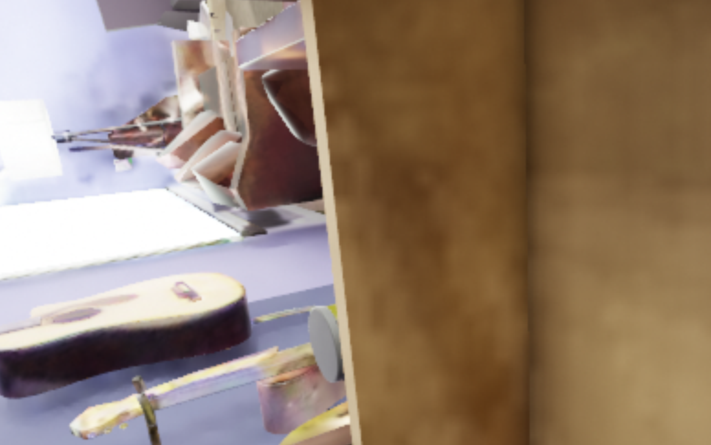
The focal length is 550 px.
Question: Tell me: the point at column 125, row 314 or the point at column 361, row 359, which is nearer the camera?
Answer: The point at column 361, row 359 is nearer the lens.

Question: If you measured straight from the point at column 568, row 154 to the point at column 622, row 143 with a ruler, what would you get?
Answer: 25 mm or so.

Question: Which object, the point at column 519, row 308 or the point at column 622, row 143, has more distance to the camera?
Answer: The point at column 519, row 308 is the farther one.

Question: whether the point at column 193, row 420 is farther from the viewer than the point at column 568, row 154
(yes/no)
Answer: Yes

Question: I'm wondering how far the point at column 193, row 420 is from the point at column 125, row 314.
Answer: Around 330 mm.

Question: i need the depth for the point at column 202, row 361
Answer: The depth is 1375 mm.

